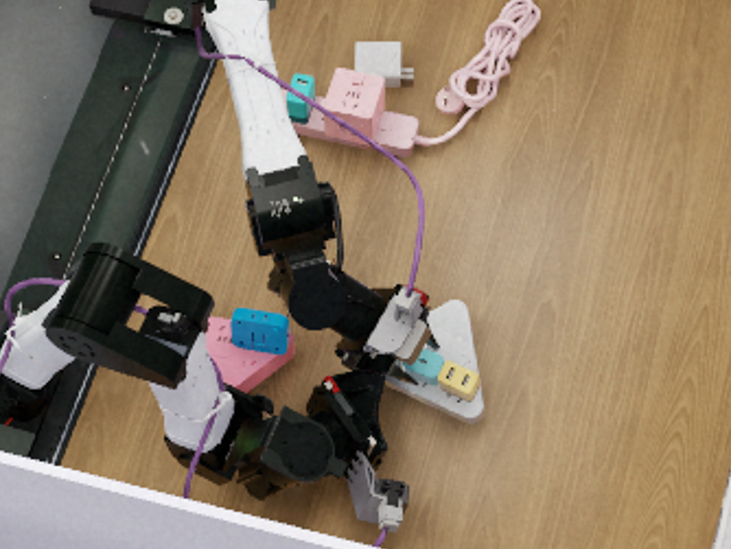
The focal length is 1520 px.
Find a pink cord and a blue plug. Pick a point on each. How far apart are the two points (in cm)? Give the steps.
Pink cord: pixel (445, 97), depth: about 180.2 cm
Blue plug: pixel (259, 333), depth: about 166.1 cm
Offset in the image plane: about 36.1 cm
Depth offset = 180.2 - 166.1 = 14.1 cm
Distance = sqrt(offset in the image plane^2 + depth offset^2) = sqrt(36.1^2 + 14.1^2) = 38.8 cm
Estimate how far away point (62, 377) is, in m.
1.734
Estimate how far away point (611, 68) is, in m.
1.839
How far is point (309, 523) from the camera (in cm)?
164.7
